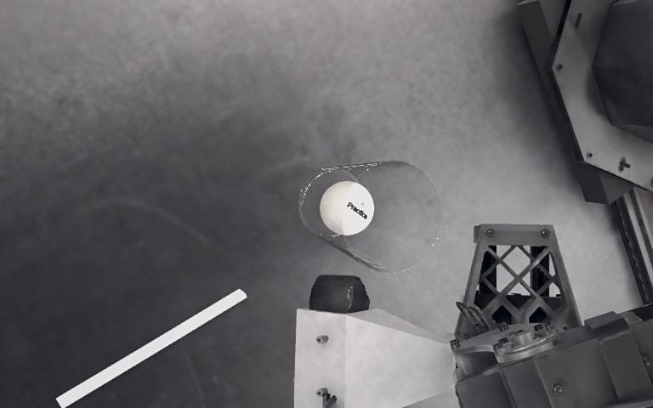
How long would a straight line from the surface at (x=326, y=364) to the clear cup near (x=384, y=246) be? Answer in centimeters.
16.9 cm

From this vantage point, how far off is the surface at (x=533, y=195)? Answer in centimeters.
65.6 cm

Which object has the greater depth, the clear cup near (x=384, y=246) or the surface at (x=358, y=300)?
the clear cup near (x=384, y=246)

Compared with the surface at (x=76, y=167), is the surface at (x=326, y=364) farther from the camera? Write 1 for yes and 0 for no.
0

